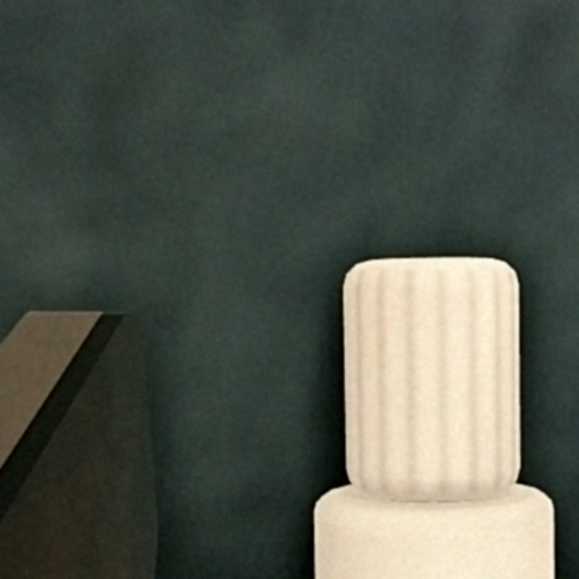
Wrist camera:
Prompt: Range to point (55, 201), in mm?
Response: approx. 108 mm

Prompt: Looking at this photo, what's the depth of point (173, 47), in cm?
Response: approx. 11 cm

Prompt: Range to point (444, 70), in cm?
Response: approx. 11 cm

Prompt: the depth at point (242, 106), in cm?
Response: approx. 11 cm

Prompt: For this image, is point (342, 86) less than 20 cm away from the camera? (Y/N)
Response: Y

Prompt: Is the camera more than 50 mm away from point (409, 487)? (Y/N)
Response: Y

